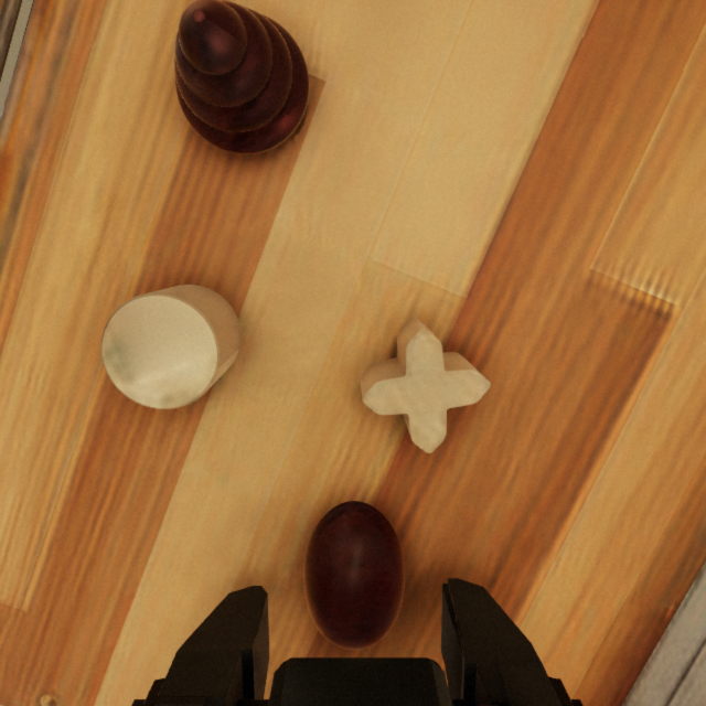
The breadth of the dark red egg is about 0.031 m.
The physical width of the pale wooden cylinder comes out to 0.037 m.
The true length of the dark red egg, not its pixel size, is 0.045 m.
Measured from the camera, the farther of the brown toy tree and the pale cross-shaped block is the pale cross-shaped block.
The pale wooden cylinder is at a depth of 0.136 m.
